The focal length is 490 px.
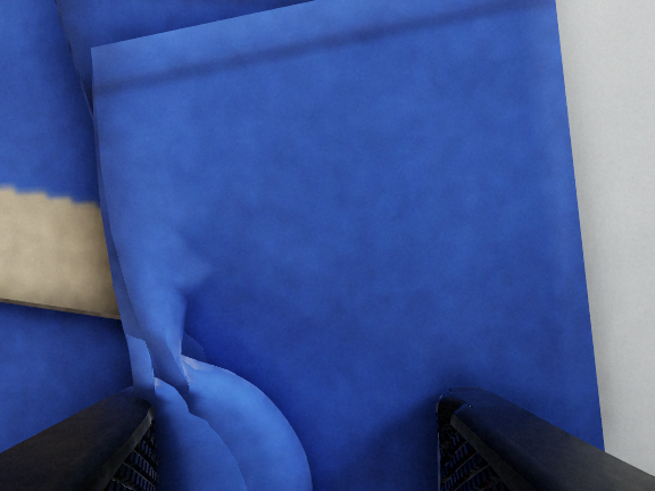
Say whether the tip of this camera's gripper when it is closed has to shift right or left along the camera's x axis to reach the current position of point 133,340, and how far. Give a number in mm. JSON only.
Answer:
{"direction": "left", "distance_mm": 22}

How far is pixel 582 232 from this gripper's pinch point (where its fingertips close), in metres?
0.057

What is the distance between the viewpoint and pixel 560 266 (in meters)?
0.068

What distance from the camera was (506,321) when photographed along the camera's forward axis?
0.225ft

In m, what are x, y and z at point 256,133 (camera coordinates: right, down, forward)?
(-0.009, -0.014, 0.063)

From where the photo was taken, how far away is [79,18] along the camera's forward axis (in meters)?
0.066

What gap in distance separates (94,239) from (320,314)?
38 mm

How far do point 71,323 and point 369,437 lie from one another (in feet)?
0.171

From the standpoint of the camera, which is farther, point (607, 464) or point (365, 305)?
point (365, 305)

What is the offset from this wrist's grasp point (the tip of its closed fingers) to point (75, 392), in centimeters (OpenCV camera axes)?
(-4.0, -0.6, 1.0)

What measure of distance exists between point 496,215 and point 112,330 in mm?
63

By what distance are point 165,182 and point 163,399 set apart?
0.089 ft

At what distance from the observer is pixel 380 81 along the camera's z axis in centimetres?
6.3

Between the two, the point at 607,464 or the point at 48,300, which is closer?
the point at 607,464

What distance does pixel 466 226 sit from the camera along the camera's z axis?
66 mm

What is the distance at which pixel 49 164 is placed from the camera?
7.6 cm

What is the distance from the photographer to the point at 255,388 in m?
0.069

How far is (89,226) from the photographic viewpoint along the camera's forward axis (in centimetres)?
7.6

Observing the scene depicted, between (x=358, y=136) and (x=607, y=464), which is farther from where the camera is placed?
(x=358, y=136)

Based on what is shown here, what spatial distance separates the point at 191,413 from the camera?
61 millimetres

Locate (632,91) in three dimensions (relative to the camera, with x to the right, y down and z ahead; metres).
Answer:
(0.050, -0.025, 0.083)

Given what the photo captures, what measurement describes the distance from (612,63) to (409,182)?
4.5cm

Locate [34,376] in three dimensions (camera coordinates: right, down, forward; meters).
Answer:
(-0.050, 0.022, 0.082)

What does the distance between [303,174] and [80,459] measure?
4.0 centimetres
